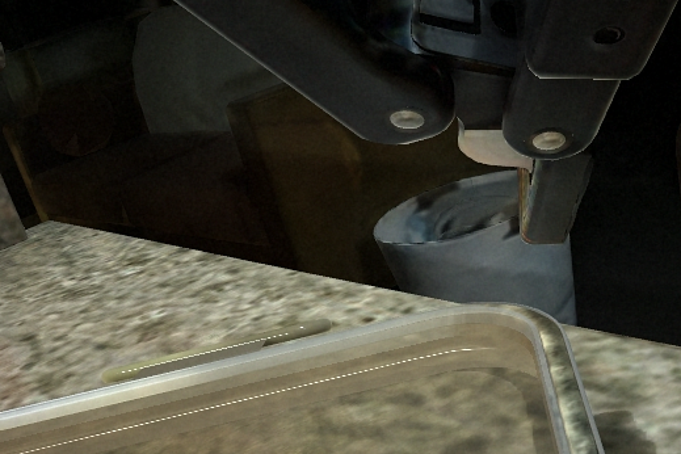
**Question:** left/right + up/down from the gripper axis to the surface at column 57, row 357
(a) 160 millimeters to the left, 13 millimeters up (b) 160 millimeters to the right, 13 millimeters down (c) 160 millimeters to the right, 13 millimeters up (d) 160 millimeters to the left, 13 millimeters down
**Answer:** a

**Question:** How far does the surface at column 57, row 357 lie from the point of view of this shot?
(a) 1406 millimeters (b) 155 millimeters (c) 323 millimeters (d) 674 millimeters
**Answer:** c

